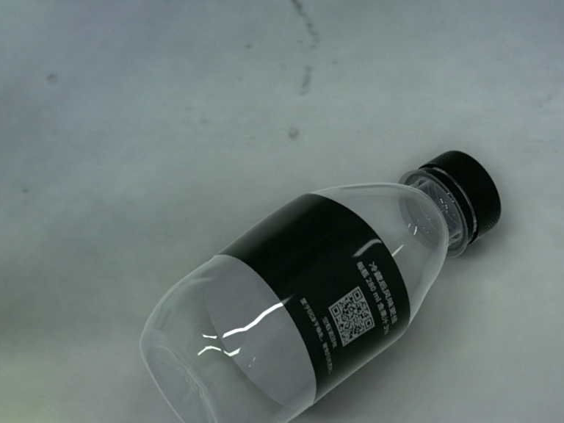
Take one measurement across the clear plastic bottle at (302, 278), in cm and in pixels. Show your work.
True size ≈ 5.9 cm
Endpoints: (260, 221), (365, 363)
Apparent size = √((365 − 260)² + (363 − 221)²) = 177 px
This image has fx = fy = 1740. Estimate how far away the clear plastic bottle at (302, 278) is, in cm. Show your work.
Distance = focal length × true size ÷ apparent size = 1740 × 5.9 ÷ 177 = 58.0 cm
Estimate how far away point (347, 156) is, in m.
0.653
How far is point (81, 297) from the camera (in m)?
0.628
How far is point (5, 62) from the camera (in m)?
0.661
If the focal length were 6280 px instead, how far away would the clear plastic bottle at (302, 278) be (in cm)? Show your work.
Distance = focal length × true size ÷ apparent size = 6280 × 5.9 ÷ 177 = 209.3 cm
